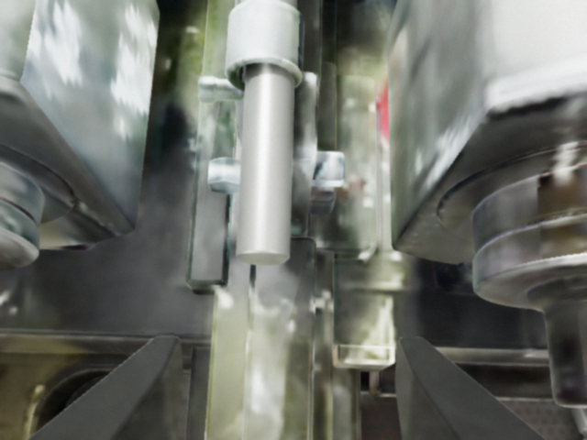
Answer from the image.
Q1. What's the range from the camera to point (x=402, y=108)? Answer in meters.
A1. 0.188 m

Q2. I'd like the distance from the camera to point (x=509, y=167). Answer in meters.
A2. 0.129 m

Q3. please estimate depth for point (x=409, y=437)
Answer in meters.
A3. 0.097 m

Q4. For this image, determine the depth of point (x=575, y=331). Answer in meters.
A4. 0.136 m

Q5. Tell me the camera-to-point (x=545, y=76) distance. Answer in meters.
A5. 0.102 m

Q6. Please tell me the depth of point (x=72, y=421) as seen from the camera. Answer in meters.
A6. 0.080 m

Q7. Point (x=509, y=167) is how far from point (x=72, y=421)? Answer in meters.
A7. 0.095 m

